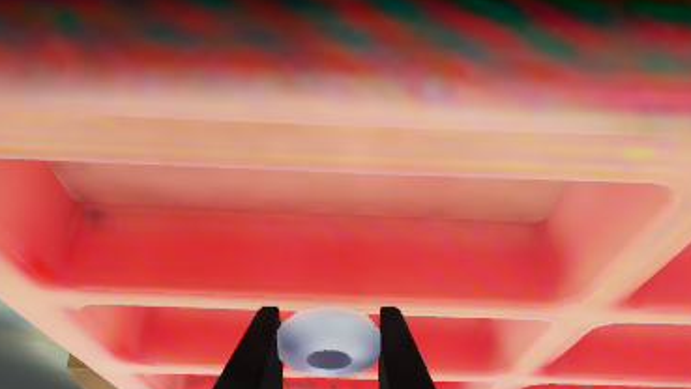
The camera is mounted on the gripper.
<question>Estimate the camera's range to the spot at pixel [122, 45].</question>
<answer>119mm.</answer>
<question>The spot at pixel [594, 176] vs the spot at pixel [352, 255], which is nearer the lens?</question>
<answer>The spot at pixel [594, 176].</answer>
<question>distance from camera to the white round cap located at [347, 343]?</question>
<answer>113mm.</answer>
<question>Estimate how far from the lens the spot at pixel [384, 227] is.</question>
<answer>199mm.</answer>
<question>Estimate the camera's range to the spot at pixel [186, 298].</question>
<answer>195mm.</answer>
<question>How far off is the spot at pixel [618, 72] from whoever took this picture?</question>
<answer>120mm.</answer>
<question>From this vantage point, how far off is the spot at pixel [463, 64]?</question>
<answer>120mm.</answer>
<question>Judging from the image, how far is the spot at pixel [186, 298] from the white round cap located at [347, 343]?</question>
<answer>94mm.</answer>
